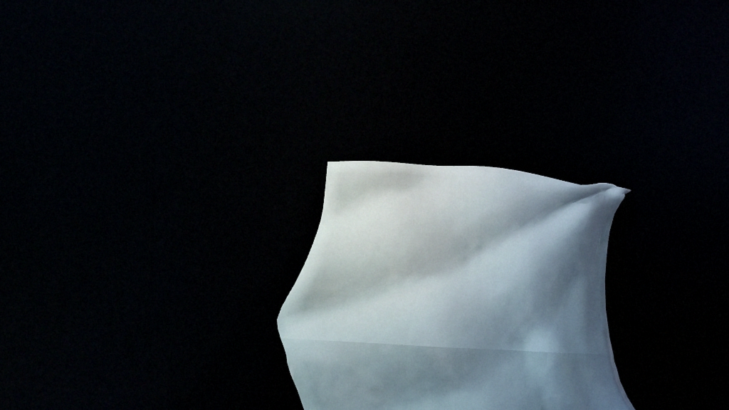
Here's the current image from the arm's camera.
I'd like the distance from the camera to the spot at x=301, y=72. Answer in centimeters. Number only. 19.3
is the camera less than 36 centimeters away from the spot at x=284, y=16
Answer yes or no. yes
Estimate the camera's range to the spot at x=594, y=3. Answer in centimeters. Number only. 19.4
What's the camera's distance to the spot at x=42, y=230 in centimeters? Number only. 19.4
Depth to the spot at x=151, y=9, please. Answer in centimeters. Number only. 19.3
In this picture, how far from the camera is the spot at x=23, y=354 in centimeters? Number only. 19.5
Along the viewing direction, how far away is the spot at x=112, y=173 in centimeters? Number only. 19.4
I want to know how far the spot at x=23, y=354 is from the spot at x=594, y=3. Answer in centimeters. Number only. 16.3
